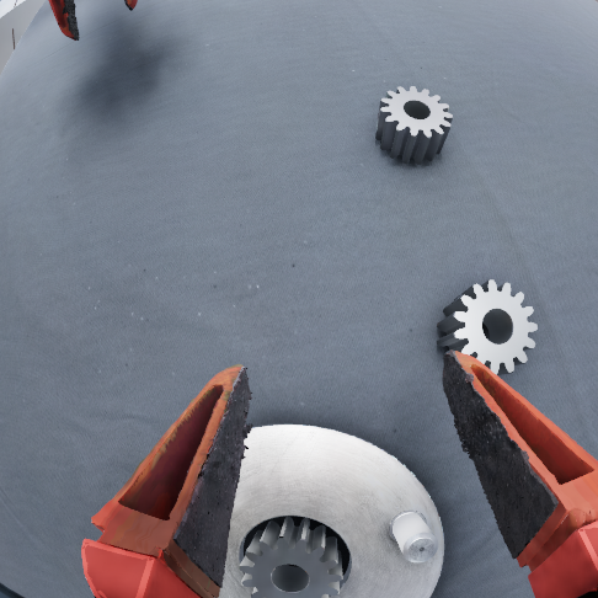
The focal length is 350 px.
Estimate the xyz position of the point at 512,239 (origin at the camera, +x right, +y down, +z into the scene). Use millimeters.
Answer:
(118, -31, 166)

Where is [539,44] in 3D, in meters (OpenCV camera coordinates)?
(0.227, -0.240, 0.211)

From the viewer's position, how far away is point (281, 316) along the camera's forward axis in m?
0.17

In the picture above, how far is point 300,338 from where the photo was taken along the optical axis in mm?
163

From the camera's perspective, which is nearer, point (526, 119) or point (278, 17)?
point (526, 119)

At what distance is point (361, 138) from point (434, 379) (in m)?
0.14

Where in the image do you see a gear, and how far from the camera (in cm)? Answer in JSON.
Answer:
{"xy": [407, 124], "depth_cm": 16.1}

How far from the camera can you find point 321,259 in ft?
0.57

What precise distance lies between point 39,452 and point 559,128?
1.351ft

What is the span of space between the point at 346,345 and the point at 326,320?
1.5 cm

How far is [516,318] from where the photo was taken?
0.13 m

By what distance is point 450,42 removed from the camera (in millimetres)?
212

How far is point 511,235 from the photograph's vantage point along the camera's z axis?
0.17 m

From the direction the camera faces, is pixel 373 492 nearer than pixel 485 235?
Yes

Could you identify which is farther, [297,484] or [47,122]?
[47,122]

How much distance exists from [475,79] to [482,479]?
26.1 cm

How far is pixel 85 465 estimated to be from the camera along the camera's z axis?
6.07 inches

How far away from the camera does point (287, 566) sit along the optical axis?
13.3 cm
